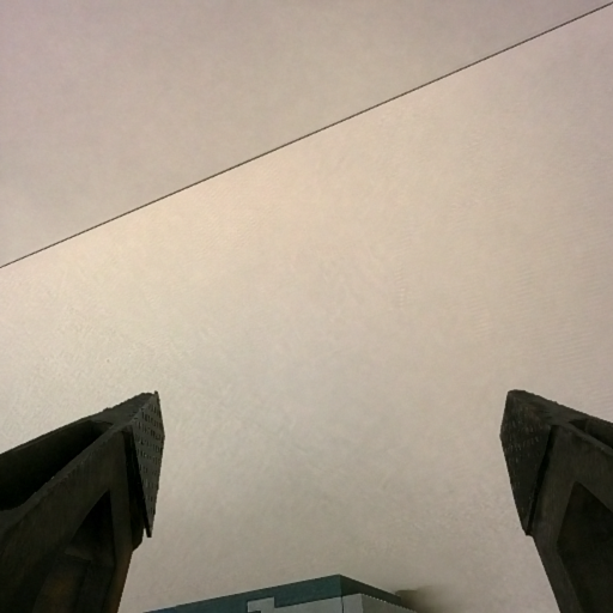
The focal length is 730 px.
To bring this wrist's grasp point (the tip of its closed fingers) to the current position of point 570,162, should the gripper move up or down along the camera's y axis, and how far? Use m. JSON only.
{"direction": "up", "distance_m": 0.125}

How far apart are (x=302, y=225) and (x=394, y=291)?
4.55 inches

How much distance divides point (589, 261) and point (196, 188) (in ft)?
1.233

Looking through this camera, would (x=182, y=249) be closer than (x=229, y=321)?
No

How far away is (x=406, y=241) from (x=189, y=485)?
240 millimetres

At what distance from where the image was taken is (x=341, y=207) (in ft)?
1.907

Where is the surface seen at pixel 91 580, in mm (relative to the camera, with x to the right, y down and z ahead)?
(-36, 45, 120)

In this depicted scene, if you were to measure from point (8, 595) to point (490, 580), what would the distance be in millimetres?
363

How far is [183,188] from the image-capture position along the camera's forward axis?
0.696 m

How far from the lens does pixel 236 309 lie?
0.589 m

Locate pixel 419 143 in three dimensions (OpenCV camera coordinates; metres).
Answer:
(0.089, -0.129, 0.570)

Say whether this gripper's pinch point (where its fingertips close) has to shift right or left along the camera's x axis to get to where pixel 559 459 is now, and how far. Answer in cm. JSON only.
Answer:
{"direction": "right", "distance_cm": 3.7}

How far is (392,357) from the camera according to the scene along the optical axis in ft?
1.622

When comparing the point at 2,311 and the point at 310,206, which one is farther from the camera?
the point at 2,311

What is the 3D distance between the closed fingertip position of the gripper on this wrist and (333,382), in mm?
368

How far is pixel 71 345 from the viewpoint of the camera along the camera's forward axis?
2.221 feet

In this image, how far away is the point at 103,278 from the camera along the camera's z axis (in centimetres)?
69.8

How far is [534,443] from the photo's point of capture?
0.131 metres

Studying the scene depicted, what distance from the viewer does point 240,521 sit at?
0.496 metres

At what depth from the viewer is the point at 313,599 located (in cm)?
35.2

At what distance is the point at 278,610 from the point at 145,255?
15.86 inches

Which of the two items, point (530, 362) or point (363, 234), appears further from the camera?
point (363, 234)

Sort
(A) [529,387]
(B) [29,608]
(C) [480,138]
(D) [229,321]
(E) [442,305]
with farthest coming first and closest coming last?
(D) [229,321] → (C) [480,138] → (E) [442,305] → (A) [529,387] → (B) [29,608]

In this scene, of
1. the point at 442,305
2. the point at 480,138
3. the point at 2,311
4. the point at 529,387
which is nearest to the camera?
the point at 529,387

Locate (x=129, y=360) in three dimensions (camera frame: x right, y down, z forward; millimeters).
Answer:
(-153, 47, 626)

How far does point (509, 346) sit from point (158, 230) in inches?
14.52

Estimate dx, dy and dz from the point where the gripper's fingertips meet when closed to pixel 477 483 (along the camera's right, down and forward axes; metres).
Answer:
(0.094, 0.077, 0.283)
